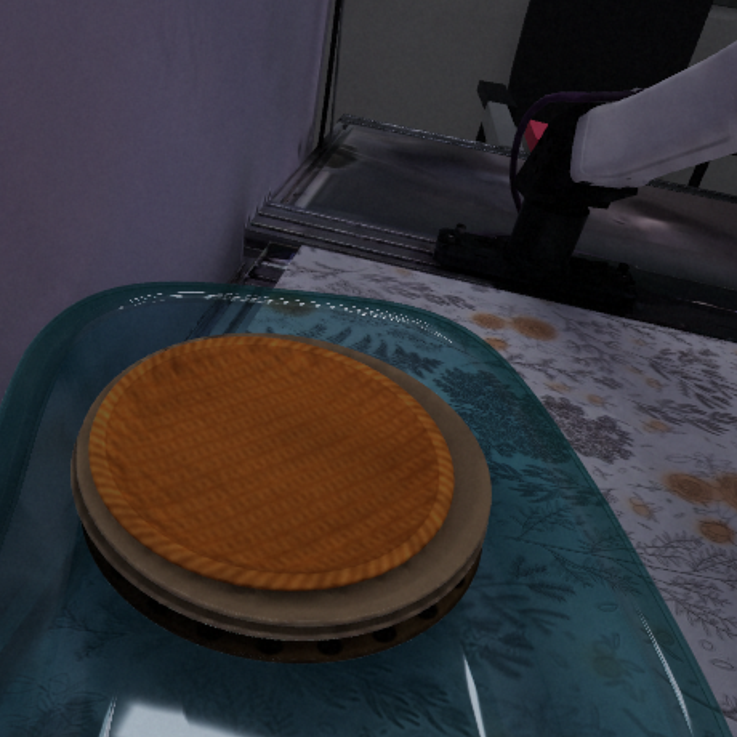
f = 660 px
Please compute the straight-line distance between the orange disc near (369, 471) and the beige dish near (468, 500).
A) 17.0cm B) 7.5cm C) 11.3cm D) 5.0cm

D

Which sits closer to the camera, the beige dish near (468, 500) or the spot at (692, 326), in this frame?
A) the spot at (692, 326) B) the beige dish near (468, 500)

B

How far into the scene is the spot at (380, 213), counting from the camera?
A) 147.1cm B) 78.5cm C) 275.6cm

B

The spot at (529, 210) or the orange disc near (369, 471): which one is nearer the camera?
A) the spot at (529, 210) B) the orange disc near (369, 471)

B

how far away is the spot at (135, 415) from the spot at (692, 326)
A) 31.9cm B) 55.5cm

B

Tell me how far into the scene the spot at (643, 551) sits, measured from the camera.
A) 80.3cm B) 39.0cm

B

